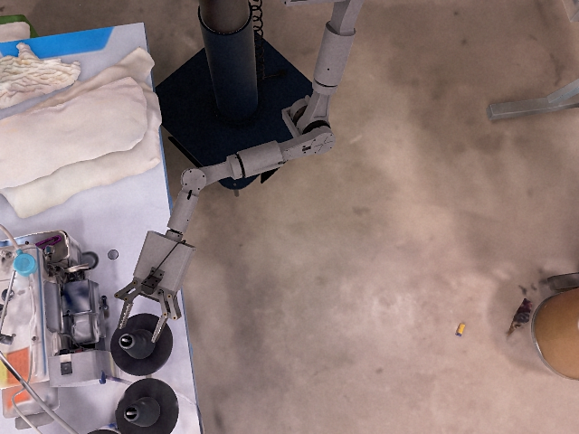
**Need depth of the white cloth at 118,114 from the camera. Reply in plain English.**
Relative to the camera, the white cloth at 118,114 sits at a depth of 1.47 metres.

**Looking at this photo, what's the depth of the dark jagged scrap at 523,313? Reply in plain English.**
The estimated depth of the dark jagged scrap at 523,313 from the camera is 2.21 metres.

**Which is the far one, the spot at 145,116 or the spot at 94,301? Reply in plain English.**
Measured from the camera, the farther of the spot at 145,116 and the spot at 94,301 is the spot at 145,116.

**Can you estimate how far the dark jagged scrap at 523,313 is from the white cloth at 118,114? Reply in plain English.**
The dark jagged scrap at 523,313 lies at a distance from the white cloth at 118,114 of about 1.66 metres.

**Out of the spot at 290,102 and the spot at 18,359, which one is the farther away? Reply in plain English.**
Checking the spot at 290,102 against the spot at 18,359, the farther from the camera turns out to be the spot at 290,102.

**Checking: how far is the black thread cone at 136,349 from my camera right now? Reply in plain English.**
The image puts the black thread cone at 136,349 at a depth of 1.13 metres.

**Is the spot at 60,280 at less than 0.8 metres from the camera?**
nope

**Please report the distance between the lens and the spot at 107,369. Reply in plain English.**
In camera coordinates, the spot at 107,369 has a depth of 1.25 metres.

